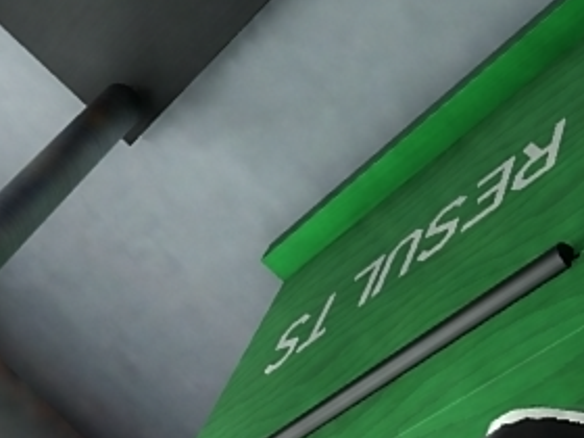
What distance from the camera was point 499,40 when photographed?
0.858 feet

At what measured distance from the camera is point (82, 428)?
394 mm

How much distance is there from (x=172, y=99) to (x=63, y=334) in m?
0.12

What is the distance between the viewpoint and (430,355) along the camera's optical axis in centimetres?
17.4

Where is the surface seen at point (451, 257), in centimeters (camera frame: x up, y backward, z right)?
(-0.7, -20.4, 3.0)

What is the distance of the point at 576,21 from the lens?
243mm

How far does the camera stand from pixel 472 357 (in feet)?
0.53

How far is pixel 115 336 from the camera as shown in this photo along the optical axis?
361 millimetres

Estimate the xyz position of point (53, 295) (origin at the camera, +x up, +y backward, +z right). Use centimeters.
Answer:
(-2.6, -36.0, -8.2)

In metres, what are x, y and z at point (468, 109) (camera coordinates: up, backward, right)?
(0.027, -0.262, 0.043)

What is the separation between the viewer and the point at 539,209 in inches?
7.29

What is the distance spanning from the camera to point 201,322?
1.130 feet

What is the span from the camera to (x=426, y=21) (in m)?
0.27
